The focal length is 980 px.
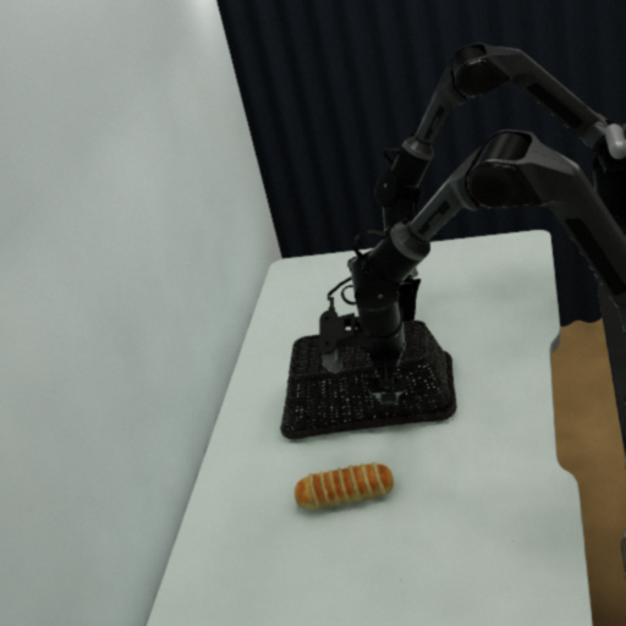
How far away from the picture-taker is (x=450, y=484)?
1.44 m

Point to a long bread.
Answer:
[322, 493]

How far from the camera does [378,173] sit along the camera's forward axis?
9.424ft

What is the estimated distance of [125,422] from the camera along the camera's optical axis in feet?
4.49

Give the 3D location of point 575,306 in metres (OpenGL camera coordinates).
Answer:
(0.813, 0.021, -3.028)

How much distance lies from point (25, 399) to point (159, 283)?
48.0 cm

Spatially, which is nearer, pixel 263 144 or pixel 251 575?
pixel 251 575

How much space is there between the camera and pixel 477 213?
2907mm

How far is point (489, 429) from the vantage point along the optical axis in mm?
1531

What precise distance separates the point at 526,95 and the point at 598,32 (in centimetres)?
25.1

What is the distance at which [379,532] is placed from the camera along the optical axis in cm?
138.5

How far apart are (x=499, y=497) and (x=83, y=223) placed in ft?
2.28

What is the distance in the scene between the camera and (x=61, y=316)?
48.02 inches

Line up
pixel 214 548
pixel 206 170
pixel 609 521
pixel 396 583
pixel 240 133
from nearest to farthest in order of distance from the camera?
1. pixel 396 583
2. pixel 214 548
3. pixel 206 170
4. pixel 240 133
5. pixel 609 521

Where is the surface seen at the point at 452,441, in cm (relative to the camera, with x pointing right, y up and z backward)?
(21.8, -20.1, -152.4)

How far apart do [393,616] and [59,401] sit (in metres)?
0.50

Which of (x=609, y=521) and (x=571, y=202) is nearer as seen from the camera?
(x=571, y=202)

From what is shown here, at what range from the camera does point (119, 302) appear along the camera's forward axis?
4.581ft
